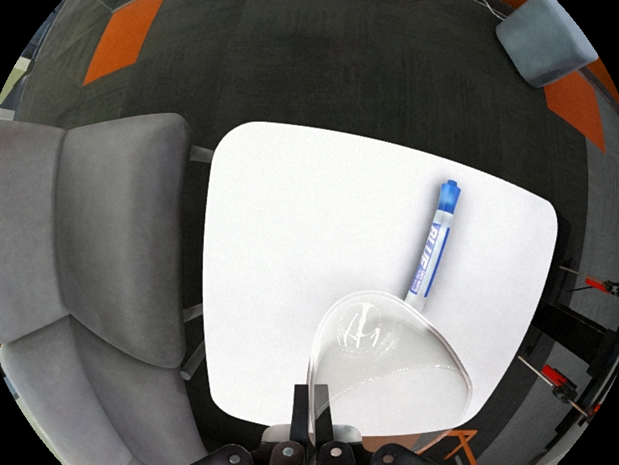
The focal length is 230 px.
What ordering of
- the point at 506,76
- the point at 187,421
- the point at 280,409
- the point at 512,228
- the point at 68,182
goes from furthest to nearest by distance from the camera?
the point at 506,76 > the point at 187,421 > the point at 68,182 > the point at 280,409 > the point at 512,228

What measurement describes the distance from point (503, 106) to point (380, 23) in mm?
680

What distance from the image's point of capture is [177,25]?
2.405 feet

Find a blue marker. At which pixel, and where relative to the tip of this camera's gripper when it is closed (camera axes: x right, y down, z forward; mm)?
[442,227], offset (111, -92, 71)

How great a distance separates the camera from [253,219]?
0.201m

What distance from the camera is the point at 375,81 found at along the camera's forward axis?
0.745 m

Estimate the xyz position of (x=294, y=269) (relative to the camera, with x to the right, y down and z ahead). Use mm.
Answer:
(-13, 32, 204)

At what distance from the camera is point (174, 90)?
0.785 m

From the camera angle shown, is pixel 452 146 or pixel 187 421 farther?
pixel 452 146

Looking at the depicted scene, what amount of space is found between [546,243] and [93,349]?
3.907 feet

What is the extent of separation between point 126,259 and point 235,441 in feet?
4.724

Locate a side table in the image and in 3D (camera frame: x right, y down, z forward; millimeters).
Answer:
(455, 431), at (985, 1337, 940)

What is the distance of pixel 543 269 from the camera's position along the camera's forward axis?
7.43 inches

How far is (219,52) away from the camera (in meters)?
0.754

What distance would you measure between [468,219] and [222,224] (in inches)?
9.17

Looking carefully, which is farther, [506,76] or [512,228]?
[506,76]

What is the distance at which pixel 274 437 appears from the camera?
0.068 meters

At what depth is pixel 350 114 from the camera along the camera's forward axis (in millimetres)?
770

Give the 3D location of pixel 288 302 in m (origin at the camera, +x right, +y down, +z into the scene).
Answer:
(-0.019, 0.064, 0.209)
